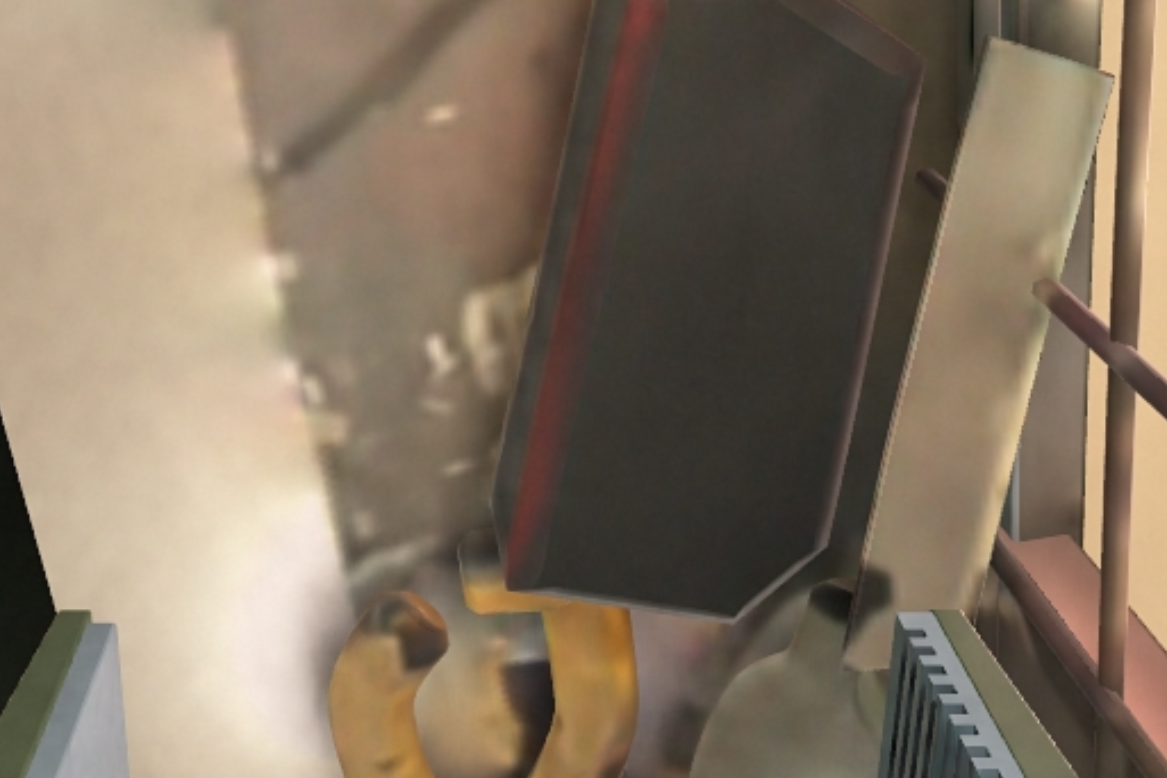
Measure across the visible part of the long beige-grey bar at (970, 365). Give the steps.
Real size ~ 1.8 cm
Endpoints: (907, 350), (1034, 382)
Apparent size = sqrt((1034 - 907)**2 + (382 - 350)**2) = 131 px
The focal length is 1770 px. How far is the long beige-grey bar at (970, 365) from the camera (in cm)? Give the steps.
Distance from the camera = focal length * real size / apparent size = 1770 * 1.8 / 131 = 24.3 cm
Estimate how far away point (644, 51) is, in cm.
23.8
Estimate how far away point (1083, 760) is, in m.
0.27
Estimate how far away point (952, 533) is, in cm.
26.1
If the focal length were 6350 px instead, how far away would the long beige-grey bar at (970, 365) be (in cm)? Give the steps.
Distance from the camera = focal length * real size / apparent size = 6350 * 1.8 / 131 = 87.3 cm
